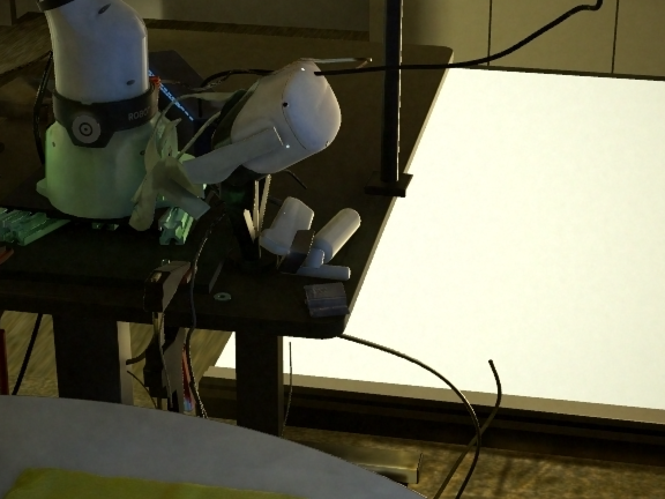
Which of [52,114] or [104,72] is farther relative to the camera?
[52,114]

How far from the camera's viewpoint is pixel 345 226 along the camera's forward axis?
1.81 metres

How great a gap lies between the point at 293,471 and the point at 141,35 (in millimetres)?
551

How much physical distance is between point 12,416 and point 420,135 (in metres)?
0.83

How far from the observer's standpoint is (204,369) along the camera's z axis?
319.4 centimetres

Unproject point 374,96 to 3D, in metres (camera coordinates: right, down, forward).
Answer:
(0.065, -0.236, 2.342)

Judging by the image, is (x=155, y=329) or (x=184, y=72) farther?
(x=184, y=72)

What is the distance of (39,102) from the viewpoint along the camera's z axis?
6.290 feet

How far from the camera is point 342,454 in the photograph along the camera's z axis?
2.79m

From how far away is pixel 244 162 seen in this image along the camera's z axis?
164.8 centimetres

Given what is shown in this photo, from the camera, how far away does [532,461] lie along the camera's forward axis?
9.399 ft

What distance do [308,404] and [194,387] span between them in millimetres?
1312

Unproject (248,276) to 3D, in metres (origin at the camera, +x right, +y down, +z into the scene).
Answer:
(-0.097, 0.031, 1.749)

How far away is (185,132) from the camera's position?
2106mm

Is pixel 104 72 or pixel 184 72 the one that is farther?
pixel 184 72

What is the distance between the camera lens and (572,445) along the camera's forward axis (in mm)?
2868

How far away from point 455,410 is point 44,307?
1.37 metres
